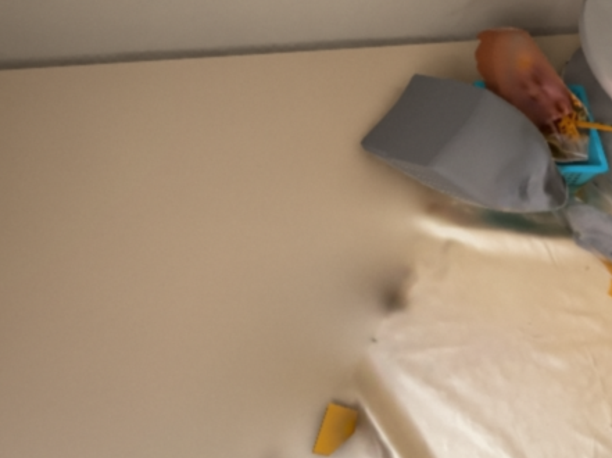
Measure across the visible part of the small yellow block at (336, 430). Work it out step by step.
True span ≈ 5.6 cm
Opposite edges: (328, 456), (344, 408)
Apparent span = √((344 − 328)² + (456 − 408)²) = 51 px
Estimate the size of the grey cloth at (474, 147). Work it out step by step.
True span ≈ 25.9 cm
Opposite edges: (395, 104), (568, 198)
Apparent span = √((568 − 395)² + (198 − 104)²) = 197 px
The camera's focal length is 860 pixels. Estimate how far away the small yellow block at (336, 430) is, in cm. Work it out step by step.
Depth = focal length × true span ÷ apparent span = 860 × 5.6 ÷ 51 = 94.4 cm
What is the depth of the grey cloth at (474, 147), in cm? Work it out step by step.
Depth = focal length × true span ÷ apparent span = 860 × 25.9 ÷ 197 = 113.1 cm
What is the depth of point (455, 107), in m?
1.11
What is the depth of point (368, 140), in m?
1.15
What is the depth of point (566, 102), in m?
1.16
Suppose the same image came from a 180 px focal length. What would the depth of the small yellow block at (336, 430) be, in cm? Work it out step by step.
Depth = focal length × true span ÷ apparent span = 180 × 5.6 ÷ 51 = 19.8 cm
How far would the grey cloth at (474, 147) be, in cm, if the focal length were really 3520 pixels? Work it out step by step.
Depth = focal length × true span ÷ apparent span = 3520 × 25.9 ÷ 197 = 462.8 cm
